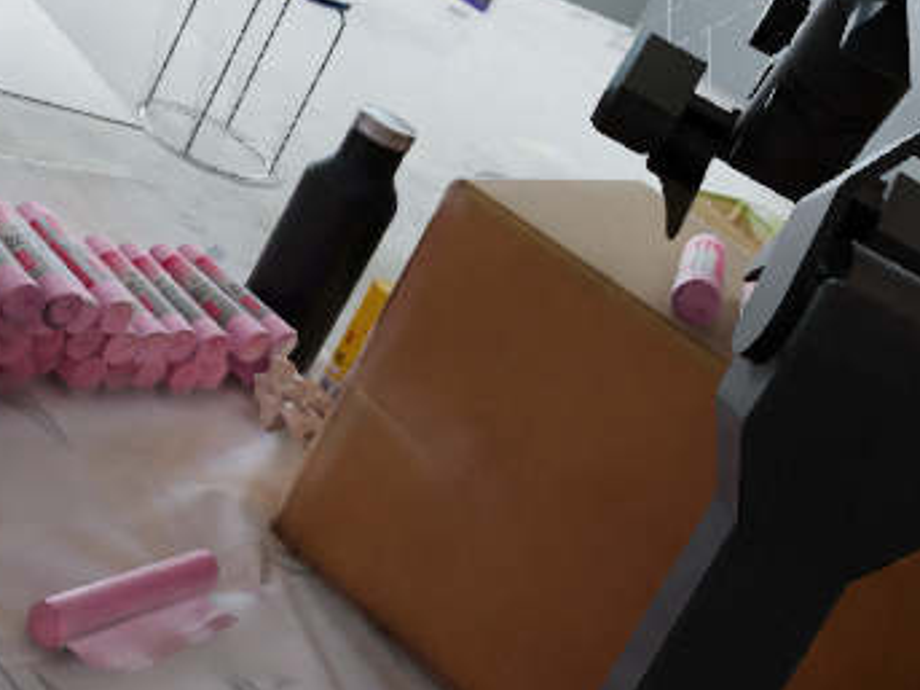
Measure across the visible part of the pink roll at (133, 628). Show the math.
Actual size ~ 5.1 cm
Edge pixels: (116, 574), (146, 668)
Size in pixels = sqrt((146 - 116)**2 + (668 - 574)**2) = 99 px
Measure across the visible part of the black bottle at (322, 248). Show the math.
Actual size ~ 7.6 cm
Edge pixels: (276, 223), (364, 271)
Size in pixels = sqrt((364 - 276)**2 + (271 - 223)**2) = 100 px
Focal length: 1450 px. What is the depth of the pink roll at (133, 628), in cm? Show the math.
Depth = focal length * actual size / size in pixels = 1450 * 5.1 / 99 = 74.7 cm
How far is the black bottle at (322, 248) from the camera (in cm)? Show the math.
Depth = focal length * actual size / size in pixels = 1450 * 7.6 / 100 = 110.2 cm
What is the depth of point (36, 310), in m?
0.839
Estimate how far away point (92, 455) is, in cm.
89.1
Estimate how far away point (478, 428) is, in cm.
83.3
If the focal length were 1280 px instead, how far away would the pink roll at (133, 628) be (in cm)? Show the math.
Depth = focal length * actual size / size in pixels = 1280 * 5.1 / 99 = 65.9 cm
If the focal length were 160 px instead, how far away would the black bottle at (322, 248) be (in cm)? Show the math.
Depth = focal length * actual size / size in pixels = 160 * 7.6 / 100 = 12.2 cm
